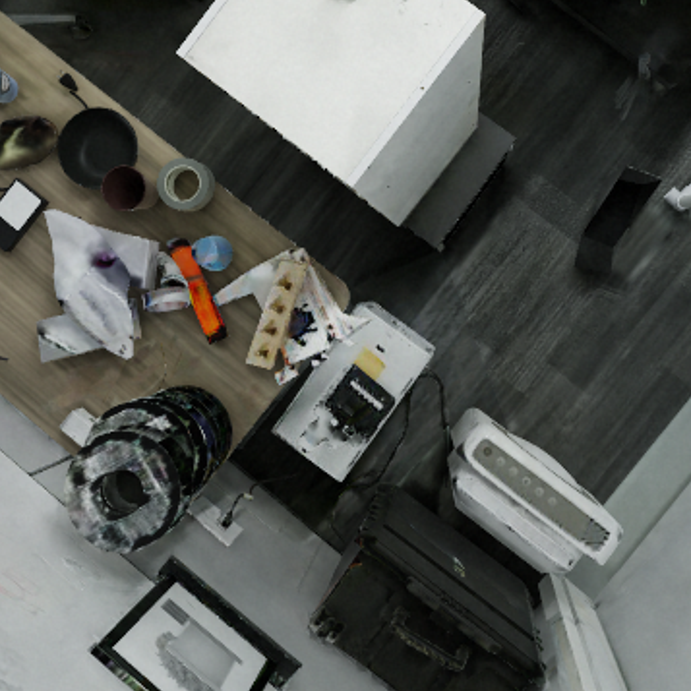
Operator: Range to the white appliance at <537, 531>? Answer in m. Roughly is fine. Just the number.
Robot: 2.2
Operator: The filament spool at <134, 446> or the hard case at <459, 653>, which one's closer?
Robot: filament spool
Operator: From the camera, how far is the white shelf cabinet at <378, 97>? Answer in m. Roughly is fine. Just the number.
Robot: 1.3
